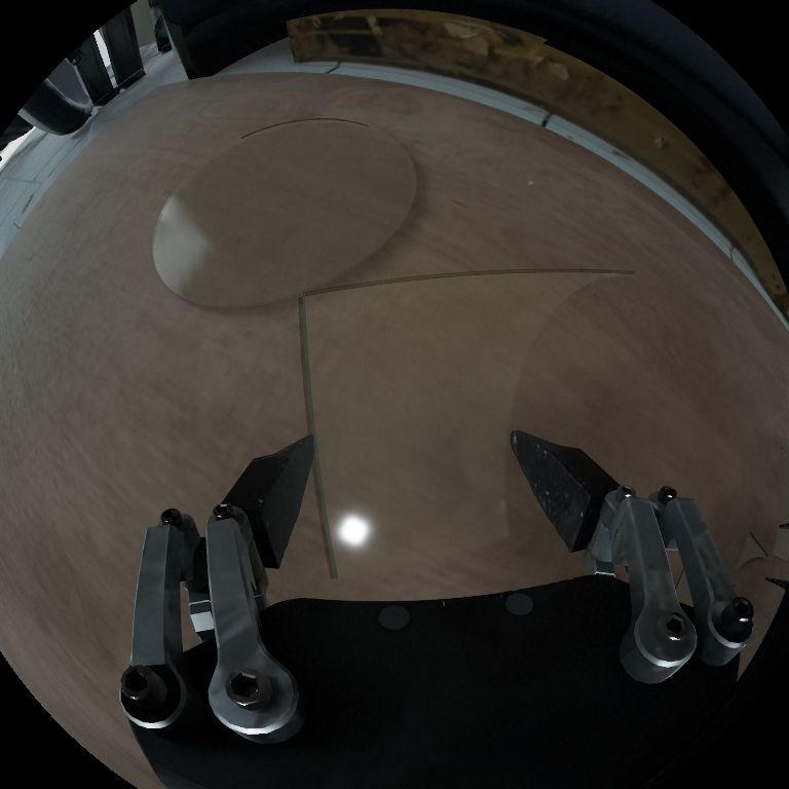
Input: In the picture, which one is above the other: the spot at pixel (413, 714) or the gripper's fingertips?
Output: the gripper's fingertips
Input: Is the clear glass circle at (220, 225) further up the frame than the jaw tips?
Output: yes
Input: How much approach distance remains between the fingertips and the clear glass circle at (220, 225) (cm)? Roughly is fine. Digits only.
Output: 11
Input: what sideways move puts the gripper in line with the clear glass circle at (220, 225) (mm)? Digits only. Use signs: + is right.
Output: -137
